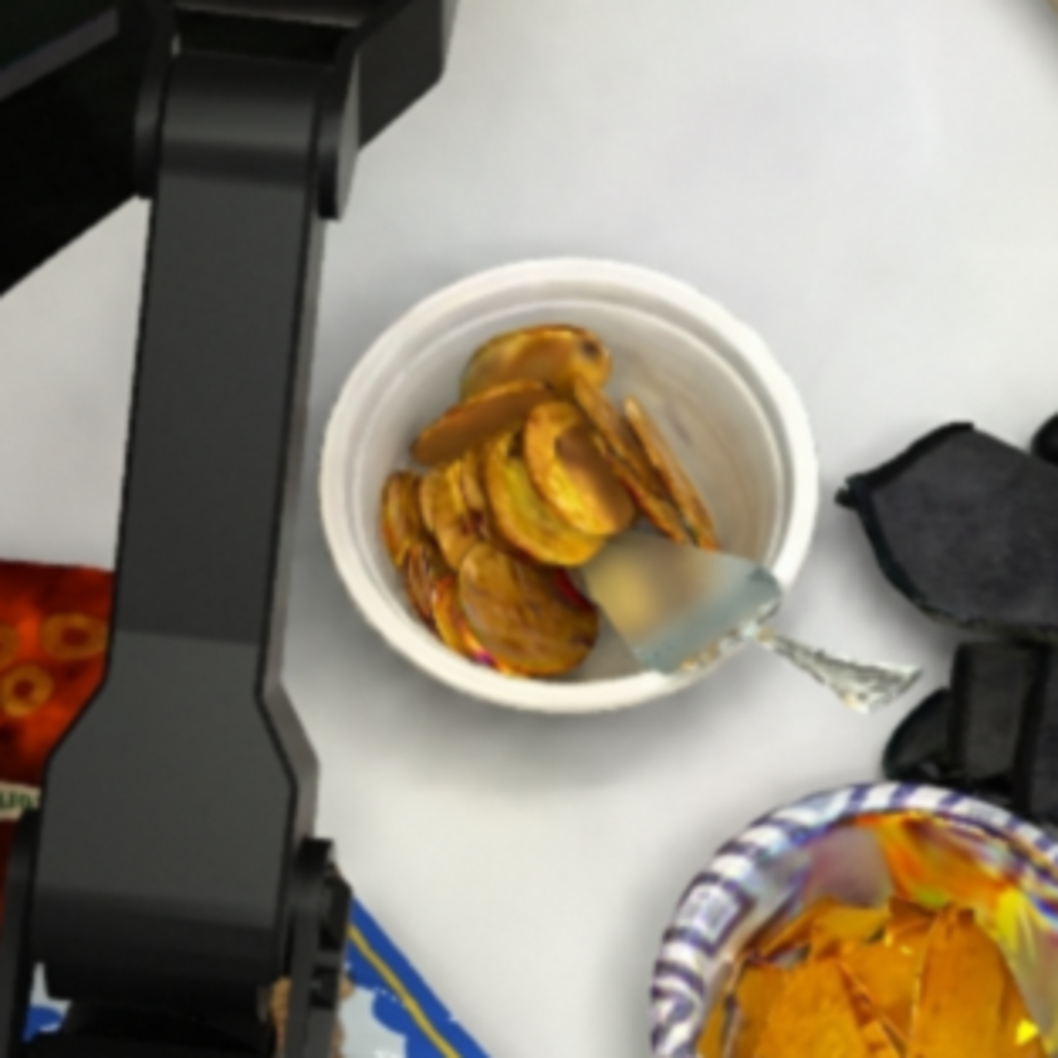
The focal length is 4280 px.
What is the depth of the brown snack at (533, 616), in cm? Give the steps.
Physical span ≈ 4.9 cm
Edge pixels: (453, 590), (597, 638)
Span in pixels = √((597 - 453)² + (638 - 590)²) = 152 px
Distance from the camera = focal length · physical span / span in pixels = 4280 · 4.9 / 152 = 138.0 cm
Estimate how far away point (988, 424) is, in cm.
141.0
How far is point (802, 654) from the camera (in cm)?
123.9
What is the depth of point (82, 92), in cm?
231.7
